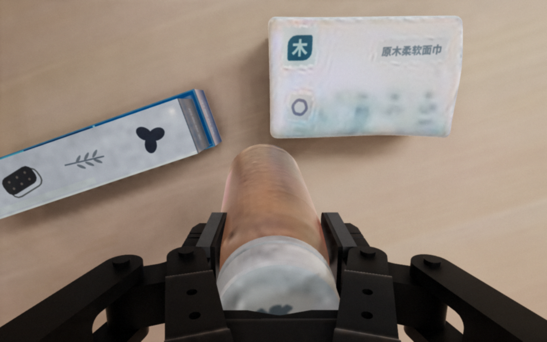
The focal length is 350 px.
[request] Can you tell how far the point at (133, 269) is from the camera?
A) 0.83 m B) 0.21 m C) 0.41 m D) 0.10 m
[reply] D) 0.10 m
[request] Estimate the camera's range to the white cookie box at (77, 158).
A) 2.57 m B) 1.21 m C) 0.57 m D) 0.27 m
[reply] D) 0.27 m
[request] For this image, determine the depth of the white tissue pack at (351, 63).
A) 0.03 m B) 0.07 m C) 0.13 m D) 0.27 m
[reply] D) 0.27 m
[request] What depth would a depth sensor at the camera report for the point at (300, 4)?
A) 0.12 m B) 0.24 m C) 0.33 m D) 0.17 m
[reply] C) 0.33 m
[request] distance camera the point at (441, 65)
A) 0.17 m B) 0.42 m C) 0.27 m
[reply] C) 0.27 m
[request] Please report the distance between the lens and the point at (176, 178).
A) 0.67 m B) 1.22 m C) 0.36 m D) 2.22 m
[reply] C) 0.36 m
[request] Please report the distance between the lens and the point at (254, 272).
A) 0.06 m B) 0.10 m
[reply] B) 0.10 m
